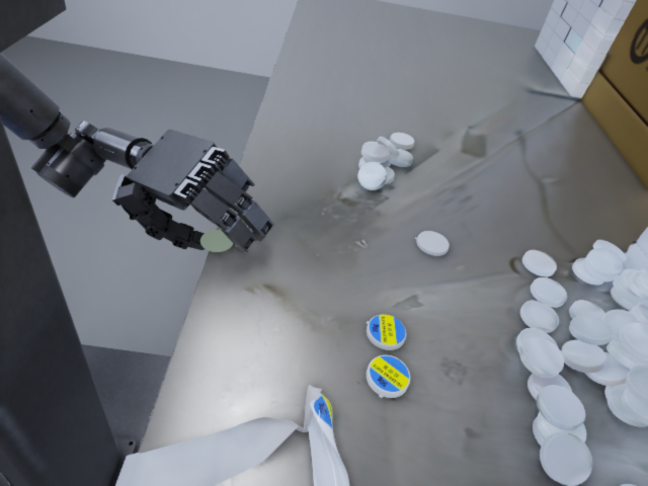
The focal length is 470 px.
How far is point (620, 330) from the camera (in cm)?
65.2
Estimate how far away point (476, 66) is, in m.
1.38
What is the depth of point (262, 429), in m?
0.48
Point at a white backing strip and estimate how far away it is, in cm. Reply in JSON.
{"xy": [215, 452], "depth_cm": 46.2}
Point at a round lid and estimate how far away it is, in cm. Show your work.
Position in the image: (560, 459)
Endpoints: (548, 475), (583, 441)
Apparent size = sqrt((583 - 548)^2 + (475 - 441)^2) = 49 px
Actual size: about 5.3 cm
Depth = focal length * actual size / apparent size = 470 * 5.3 / 49 = 50.8 cm
